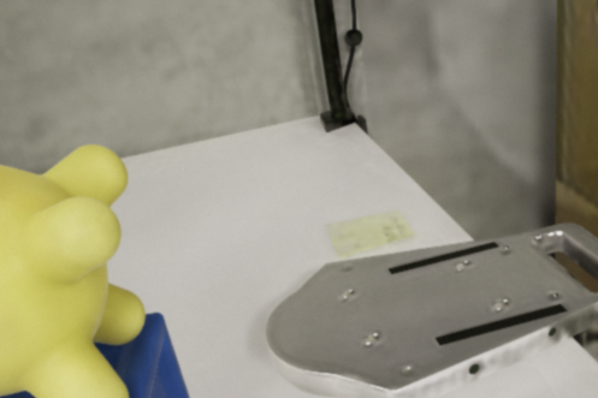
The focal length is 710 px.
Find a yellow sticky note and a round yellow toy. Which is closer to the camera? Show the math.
Yellow sticky note: pixel (353, 242), depth ≈ 68.2 cm
Round yellow toy: pixel (11, 280), depth ≈ 12.6 cm
Depths: 12.6 < 68.2
Answer: round yellow toy
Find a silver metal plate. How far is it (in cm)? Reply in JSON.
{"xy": [416, 306], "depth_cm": 53.1}
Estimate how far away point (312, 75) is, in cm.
105.7
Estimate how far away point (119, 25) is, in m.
0.971
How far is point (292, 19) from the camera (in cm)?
101.6
